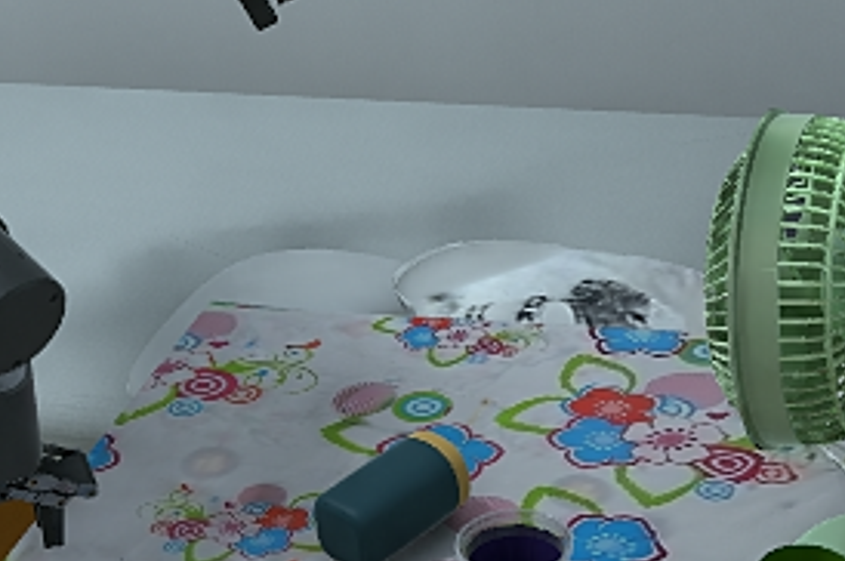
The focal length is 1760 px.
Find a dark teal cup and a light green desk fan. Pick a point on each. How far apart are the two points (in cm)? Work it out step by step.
Dark teal cup: pixel (427, 473), depth ≈ 128.3 cm
Light green desk fan: pixel (757, 315), depth ≈ 105.2 cm
Offset in the image plane ≈ 22.1 cm
Depth offset = 128.3 - 105.2 = 23.1 cm
Distance = sqrt(offset in the image plane^2 + depth offset^2) = sqrt(22.1^2 + 23.1^2) = 32.0 cm
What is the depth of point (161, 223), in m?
2.325
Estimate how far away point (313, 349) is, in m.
1.575
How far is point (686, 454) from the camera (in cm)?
138.1
